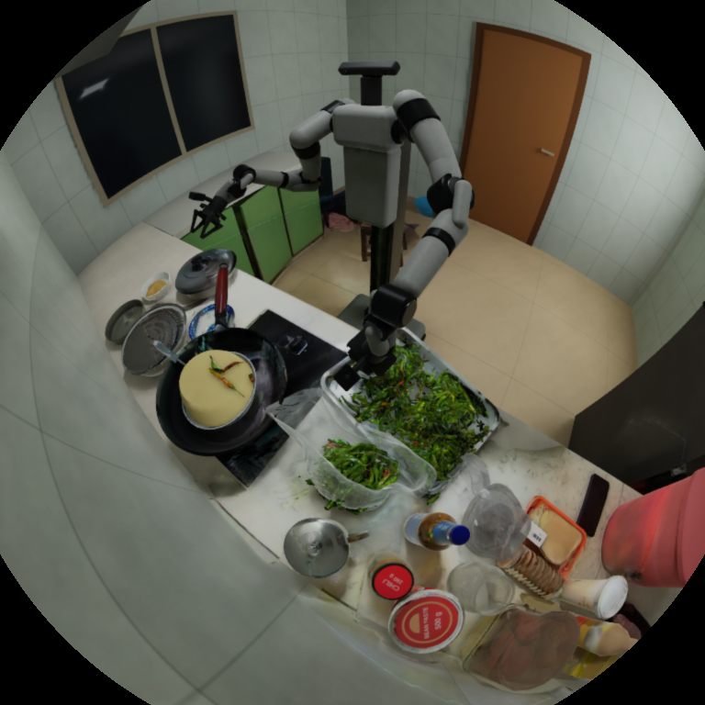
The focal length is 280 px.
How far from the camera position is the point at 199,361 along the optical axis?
0.572 m

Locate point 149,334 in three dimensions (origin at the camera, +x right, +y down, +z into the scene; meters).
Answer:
(-0.633, -0.056, 0.712)

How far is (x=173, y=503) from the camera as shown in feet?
1.149

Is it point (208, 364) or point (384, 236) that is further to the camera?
point (384, 236)

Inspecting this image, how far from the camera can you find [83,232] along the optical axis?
41.15 inches

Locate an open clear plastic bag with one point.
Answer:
[302, 419]

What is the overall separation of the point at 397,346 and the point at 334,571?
552mm

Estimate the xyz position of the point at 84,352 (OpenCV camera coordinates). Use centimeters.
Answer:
(-71.7, -0.1, 50.6)

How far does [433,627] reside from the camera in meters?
0.289

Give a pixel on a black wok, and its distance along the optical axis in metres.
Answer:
(206, 408), 0.510 metres

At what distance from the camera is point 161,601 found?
0.133 meters

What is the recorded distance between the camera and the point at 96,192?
987mm

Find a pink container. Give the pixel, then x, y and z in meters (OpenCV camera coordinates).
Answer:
[617,526], at (0.663, 0.436, 0.373)

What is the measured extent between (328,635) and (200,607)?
0.685 ft

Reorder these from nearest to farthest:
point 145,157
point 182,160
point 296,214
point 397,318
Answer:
point 397,318 < point 145,157 < point 182,160 < point 296,214

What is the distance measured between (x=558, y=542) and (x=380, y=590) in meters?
0.421

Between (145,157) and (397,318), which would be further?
(145,157)

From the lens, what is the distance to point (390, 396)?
65.2 centimetres

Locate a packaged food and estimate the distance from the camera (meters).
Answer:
(549, 550), 0.389 meters

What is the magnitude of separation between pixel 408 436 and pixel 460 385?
18.6 cm

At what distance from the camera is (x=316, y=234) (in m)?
2.245
